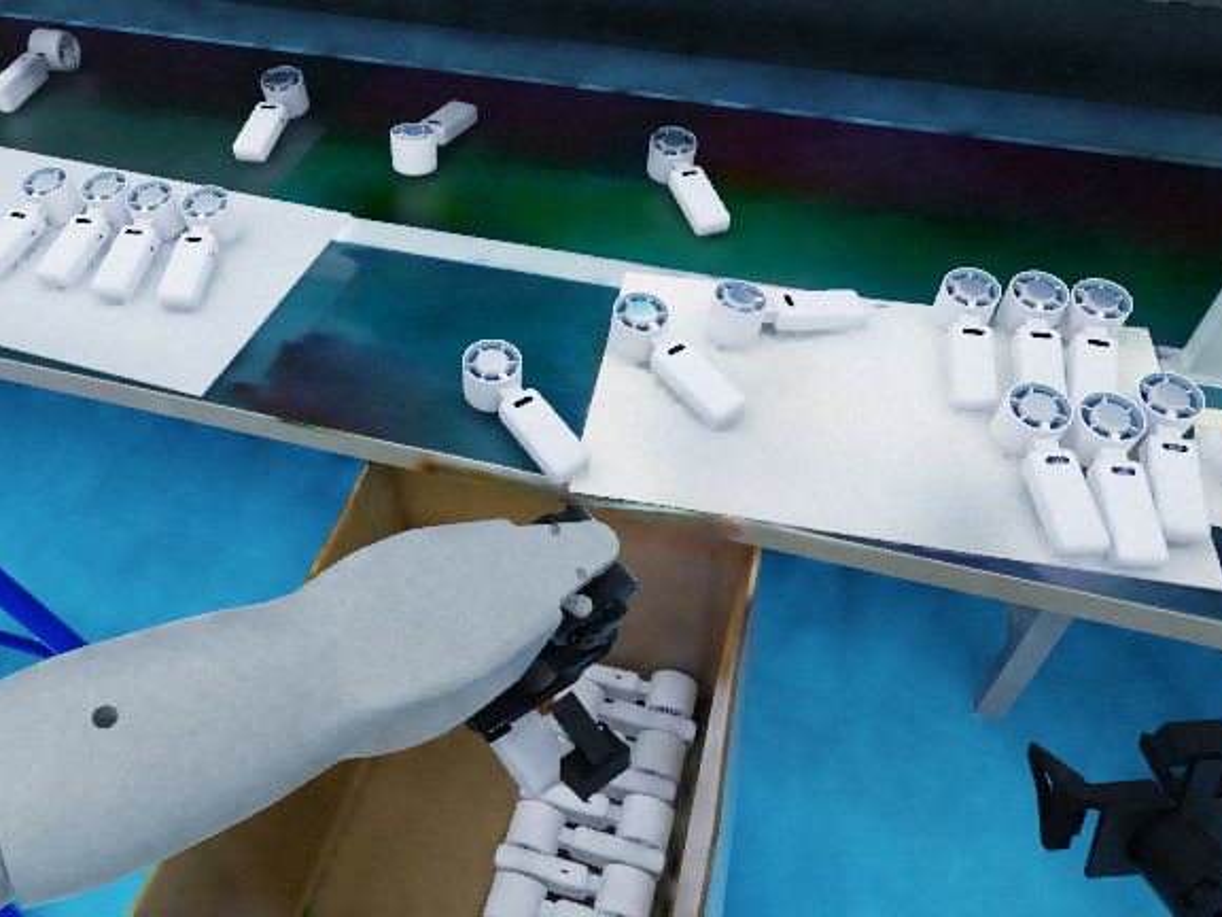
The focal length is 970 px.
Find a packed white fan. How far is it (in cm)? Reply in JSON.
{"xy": [626, 890], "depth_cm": 98.1}
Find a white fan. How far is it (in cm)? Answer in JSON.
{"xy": [151, 226], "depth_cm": 112.5}
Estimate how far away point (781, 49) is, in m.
1.464
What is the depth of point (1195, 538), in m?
0.814
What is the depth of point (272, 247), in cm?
114.5
